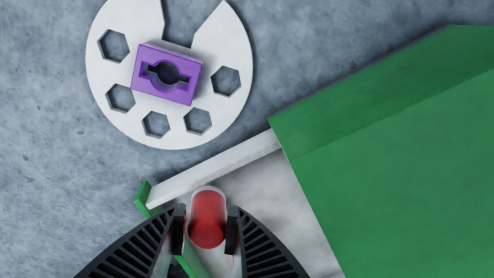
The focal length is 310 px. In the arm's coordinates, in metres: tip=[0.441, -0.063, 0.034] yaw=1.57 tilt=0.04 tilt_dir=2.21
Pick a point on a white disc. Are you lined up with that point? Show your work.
White disc: at (215, 35)
Spot straight below the gripper: (226, 196)
Error right in the image ≈ -0.009 m
Error up in the image ≈ 0.064 m
Image right, in the arm's axes = (cos(yaw), sin(yaw)) = (cos(1.57), sin(1.57)) = (0.001, 1.000)
Image up, in the arm's axes = (-sin(yaw), cos(yaw)) = (-1.000, 0.001)
Move = error right × image right + error up × image up = -0.009 × (0.001, 1.000) + 0.064 × (-1.000, 0.001) = (-0.064, -0.009) m
New position = tip + move = (0.441, -0.063) + (-0.064, -0.009) = (0.377, -0.072) m
Length of the move = √((-0.064)² + (-0.009)²) = 0.065 m
Lined up (within 0.02 m)? 0.065 ≥ 0.02, so no
